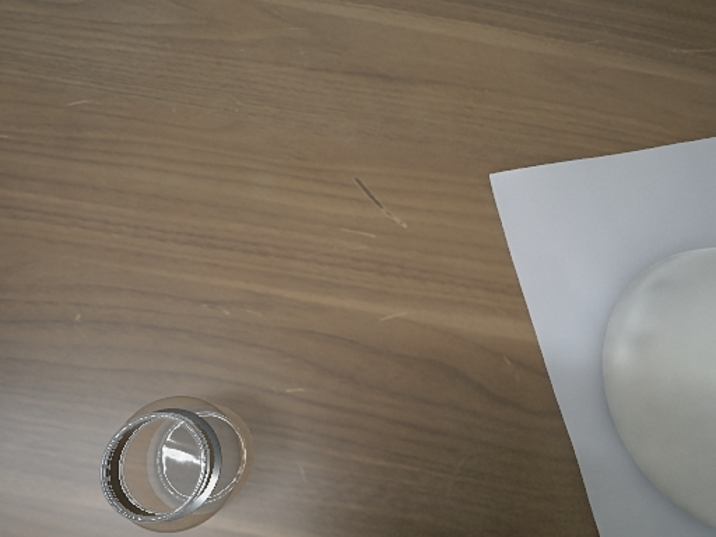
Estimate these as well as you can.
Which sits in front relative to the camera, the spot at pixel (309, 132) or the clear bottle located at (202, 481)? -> clear bottle located at (202, 481)
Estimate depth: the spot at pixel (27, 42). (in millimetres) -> 299
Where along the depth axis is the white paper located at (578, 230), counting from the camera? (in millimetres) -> 287
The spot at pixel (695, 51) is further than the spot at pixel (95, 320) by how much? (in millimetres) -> 74
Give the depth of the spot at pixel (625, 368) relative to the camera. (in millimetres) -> 251
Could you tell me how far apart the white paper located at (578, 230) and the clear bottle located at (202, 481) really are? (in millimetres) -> 222
